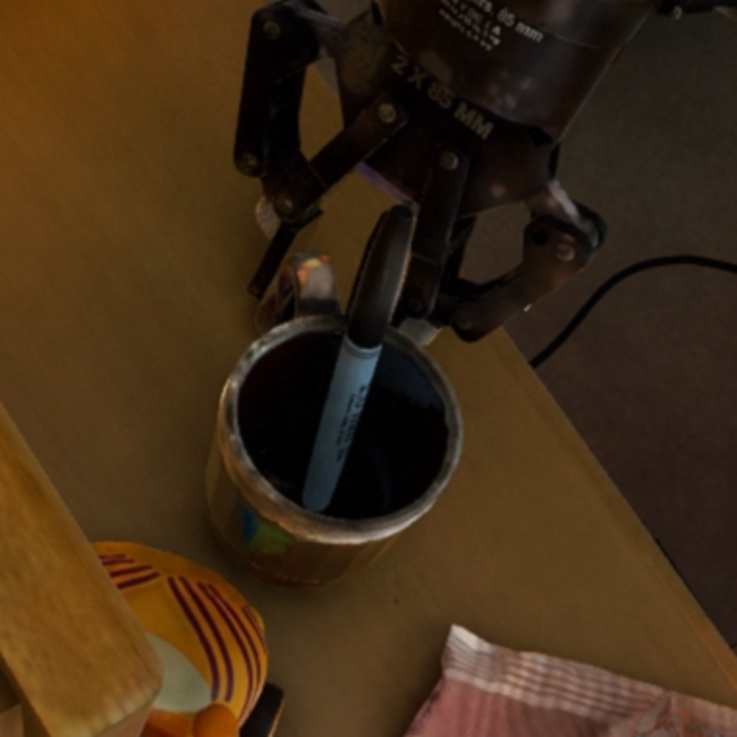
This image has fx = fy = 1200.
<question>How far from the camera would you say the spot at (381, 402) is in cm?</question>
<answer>Estimated at 41.4 centimetres.</answer>
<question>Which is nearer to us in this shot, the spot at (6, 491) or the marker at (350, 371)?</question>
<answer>The spot at (6, 491) is in front.</answer>
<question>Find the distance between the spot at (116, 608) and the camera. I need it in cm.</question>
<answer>About 17.7 centimetres from the camera.</answer>
